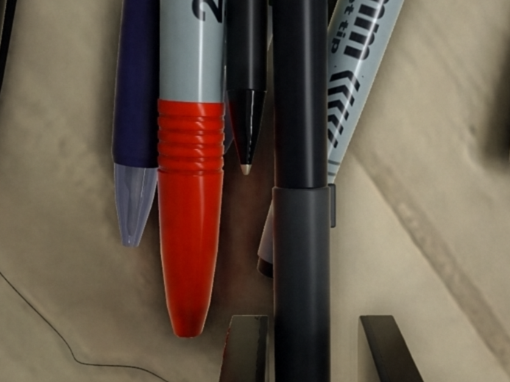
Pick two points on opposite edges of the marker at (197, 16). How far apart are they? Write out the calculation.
Real span ≈ 1.2 cm
Endpoints: (159, 16), (225, 16)
Apparent span = 225 - 159 = 66 px
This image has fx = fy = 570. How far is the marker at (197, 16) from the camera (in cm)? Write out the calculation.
Distance = focal length * real span / apparent span = 570 * 1.2 / 66 = 10.4 cm
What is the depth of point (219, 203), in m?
0.117
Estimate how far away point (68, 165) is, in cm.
12.6
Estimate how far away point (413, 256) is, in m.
0.131
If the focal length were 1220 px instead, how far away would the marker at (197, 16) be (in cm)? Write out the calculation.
Distance = focal length * real span / apparent span = 1220 * 1.2 / 66 = 22.2 cm
